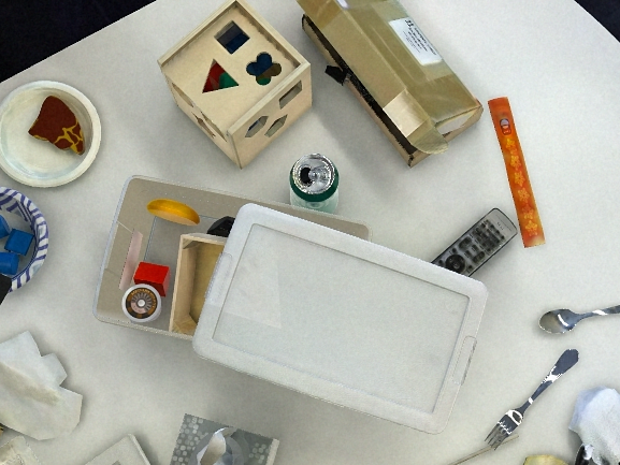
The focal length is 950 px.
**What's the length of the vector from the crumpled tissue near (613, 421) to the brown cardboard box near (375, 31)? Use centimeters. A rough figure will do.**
61 cm

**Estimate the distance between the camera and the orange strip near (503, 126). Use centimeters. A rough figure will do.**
135 cm

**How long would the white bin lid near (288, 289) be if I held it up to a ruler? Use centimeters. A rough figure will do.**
34 cm

